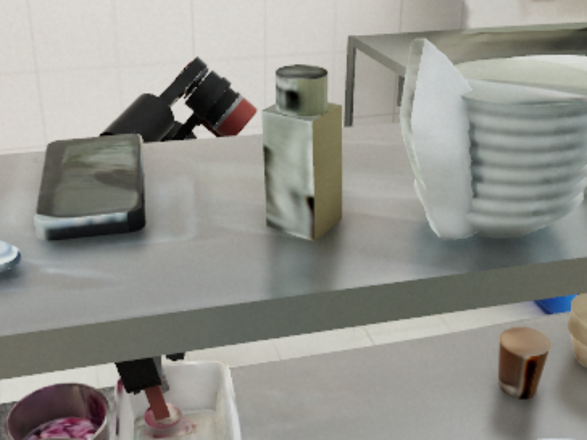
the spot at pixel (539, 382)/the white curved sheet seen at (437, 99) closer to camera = the white curved sheet seen at (437, 99)
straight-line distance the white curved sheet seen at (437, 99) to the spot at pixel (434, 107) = 7 mm
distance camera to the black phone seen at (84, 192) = 572 mm
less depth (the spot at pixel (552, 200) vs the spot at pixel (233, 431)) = the spot at pixel (552, 200)
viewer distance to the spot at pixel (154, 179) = 635 mm
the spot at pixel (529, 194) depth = 504 mm
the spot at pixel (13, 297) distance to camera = 467 mm
